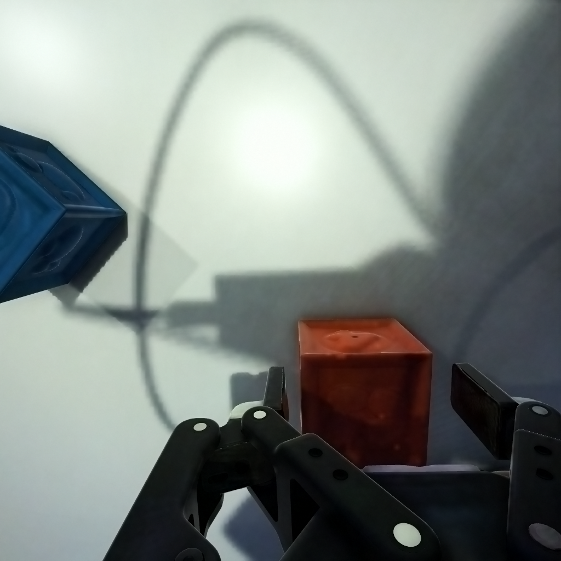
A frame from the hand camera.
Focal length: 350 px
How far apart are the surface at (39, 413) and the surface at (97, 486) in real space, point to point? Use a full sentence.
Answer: The direct distance between the surface at (39, 413) and the surface at (97, 486) works out to 5.8 cm.
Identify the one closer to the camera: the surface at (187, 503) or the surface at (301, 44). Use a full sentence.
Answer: Of the surface at (187, 503) and the surface at (301, 44), the lower depth value goes to the surface at (187, 503).
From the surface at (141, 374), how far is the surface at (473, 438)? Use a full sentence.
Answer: The segment joining the surface at (141, 374) and the surface at (473, 438) has a length of 20.0 cm.
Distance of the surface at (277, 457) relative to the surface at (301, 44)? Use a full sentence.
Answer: Taking depth into account, the surface at (301, 44) and the surface at (277, 457) are 18.5 cm apart.
